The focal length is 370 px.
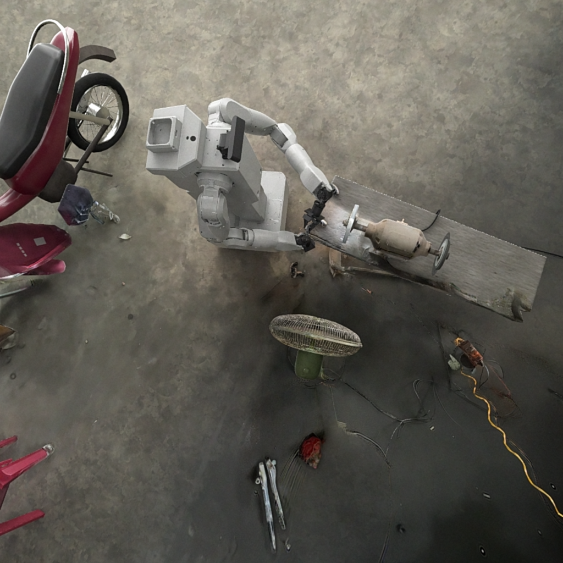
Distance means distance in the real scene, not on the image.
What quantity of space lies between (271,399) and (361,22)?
2.756 metres

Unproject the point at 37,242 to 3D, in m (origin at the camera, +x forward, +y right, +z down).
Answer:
(2.450, -1.605, -0.255)

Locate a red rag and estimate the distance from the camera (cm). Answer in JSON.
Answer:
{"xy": [314, 453], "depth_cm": 243.6}

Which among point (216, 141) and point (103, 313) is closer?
point (216, 141)

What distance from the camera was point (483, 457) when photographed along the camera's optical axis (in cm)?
230.9

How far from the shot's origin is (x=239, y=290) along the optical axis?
2.638 metres

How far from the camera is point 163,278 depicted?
2731mm

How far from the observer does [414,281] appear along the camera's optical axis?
6.632 ft

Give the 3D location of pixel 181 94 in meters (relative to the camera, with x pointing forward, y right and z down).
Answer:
(2.852, -0.769, -1.435)

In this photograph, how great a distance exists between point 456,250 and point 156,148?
1573 millimetres

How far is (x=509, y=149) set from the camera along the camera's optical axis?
2.459 meters

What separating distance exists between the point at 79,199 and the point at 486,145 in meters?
2.756

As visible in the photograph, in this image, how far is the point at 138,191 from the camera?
9.277ft

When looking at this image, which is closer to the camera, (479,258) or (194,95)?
(479,258)

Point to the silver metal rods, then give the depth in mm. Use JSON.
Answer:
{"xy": [263, 475], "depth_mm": 2452}

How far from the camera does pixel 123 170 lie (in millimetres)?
2863

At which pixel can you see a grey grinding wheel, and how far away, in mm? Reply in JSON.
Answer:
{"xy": [446, 245], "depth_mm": 1812}

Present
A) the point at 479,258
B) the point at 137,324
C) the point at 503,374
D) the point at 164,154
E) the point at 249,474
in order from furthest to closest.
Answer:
the point at 137,324 > the point at 249,474 > the point at 503,374 > the point at 479,258 > the point at 164,154

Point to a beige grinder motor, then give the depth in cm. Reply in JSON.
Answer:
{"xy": [401, 243], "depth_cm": 182.2}

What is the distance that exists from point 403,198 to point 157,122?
1680mm

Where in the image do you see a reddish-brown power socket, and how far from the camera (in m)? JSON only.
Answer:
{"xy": [468, 356], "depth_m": 2.241}

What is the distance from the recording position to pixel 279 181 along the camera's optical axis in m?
2.421
